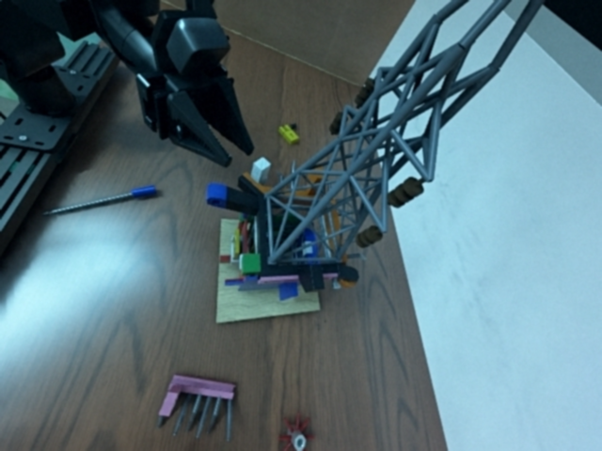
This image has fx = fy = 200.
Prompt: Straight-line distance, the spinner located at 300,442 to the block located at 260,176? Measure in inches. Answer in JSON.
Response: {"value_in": 15.1}

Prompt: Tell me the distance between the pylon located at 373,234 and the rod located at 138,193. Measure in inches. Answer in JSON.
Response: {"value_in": 16.9}

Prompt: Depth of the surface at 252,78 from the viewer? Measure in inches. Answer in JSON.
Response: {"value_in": 25.6}

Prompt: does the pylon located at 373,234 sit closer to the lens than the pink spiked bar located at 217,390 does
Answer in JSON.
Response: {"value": true}

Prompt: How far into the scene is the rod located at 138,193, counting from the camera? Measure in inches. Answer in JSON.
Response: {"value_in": 14.6}

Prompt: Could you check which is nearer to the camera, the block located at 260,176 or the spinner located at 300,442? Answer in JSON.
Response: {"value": "block"}

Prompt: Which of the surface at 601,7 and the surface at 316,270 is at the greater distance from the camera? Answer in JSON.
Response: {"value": "surface at 601,7"}

